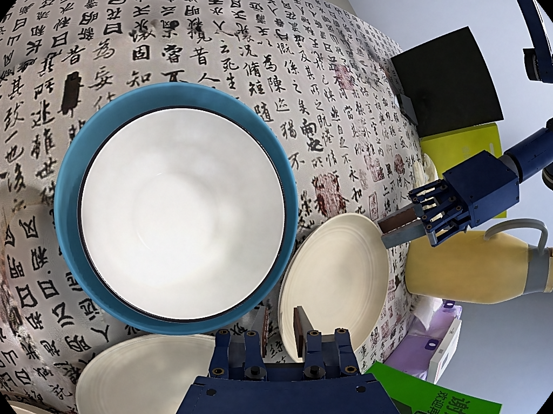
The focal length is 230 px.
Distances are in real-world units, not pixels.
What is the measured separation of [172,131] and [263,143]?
0.062 meters

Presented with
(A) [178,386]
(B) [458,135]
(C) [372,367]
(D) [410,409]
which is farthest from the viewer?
(B) [458,135]

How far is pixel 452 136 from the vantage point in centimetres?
38.5

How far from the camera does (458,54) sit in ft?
0.959

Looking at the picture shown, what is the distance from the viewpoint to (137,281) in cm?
10.9

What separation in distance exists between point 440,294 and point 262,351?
0.378m

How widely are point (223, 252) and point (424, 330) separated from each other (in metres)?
0.506

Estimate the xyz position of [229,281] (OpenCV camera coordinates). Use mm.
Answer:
(-29, 46, 135)

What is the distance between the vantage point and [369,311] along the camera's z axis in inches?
11.57

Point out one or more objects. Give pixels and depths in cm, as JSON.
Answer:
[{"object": "flat white box", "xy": [447, 343], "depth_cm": 30.3}, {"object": "white tissue", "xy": [424, 306], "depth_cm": 39.0}, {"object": "black box", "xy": [437, 99], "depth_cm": 38.2}, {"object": "white bowl", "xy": [149, 240], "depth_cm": 13.7}, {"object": "yellow thermos jug", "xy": [494, 275], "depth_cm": 23.7}]

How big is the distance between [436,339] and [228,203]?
1.653ft

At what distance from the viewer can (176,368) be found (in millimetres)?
158

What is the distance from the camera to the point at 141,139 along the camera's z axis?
111mm

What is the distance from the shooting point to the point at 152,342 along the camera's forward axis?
0.479 ft

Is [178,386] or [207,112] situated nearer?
[207,112]

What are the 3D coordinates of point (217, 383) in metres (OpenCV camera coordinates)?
(-0.025, 0.075, 0.075)

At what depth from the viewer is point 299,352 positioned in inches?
5.45
